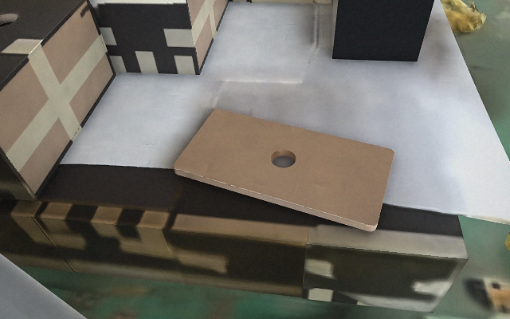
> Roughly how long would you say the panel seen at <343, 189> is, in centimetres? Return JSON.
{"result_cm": 20.4}
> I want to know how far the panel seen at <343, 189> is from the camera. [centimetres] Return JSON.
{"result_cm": 36.7}
